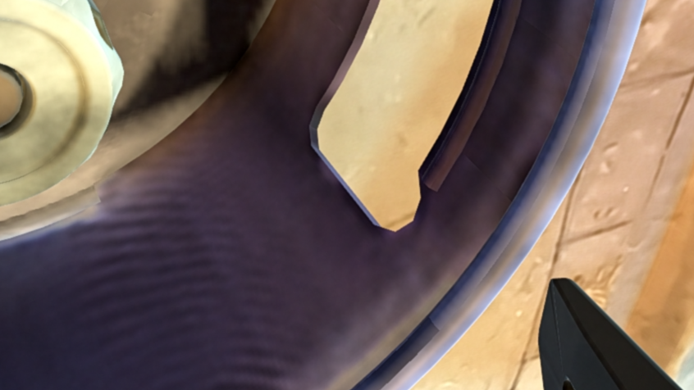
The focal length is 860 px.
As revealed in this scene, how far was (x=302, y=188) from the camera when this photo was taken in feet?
0.698

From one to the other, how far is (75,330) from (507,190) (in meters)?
0.112

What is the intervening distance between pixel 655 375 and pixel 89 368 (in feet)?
0.464

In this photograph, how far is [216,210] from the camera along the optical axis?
22.5 centimetres

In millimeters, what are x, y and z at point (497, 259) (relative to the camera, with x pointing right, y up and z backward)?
(29, -12, -167)

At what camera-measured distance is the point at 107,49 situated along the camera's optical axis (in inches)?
4.84

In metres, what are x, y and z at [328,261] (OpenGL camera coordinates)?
(-0.004, -0.016, -0.199)

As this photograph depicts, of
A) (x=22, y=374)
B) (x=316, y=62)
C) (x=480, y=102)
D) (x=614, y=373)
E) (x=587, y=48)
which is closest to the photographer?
(x=614, y=373)

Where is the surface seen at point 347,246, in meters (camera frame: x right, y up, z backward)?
(0.000, -0.012, -0.198)

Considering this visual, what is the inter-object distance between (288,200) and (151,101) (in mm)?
50

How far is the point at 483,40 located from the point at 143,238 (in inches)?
4.23

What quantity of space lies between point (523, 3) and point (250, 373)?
0.099 m

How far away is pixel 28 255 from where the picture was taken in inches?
9.01

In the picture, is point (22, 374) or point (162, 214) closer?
point (22, 374)

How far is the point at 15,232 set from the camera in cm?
25.1

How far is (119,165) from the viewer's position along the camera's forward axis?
9.70 inches

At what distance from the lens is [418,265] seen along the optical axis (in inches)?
7.22

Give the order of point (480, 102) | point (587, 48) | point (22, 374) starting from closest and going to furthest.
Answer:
1. point (587, 48)
2. point (480, 102)
3. point (22, 374)

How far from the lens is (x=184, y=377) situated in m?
0.197

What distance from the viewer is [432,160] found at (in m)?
0.184

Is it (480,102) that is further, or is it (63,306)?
(63,306)
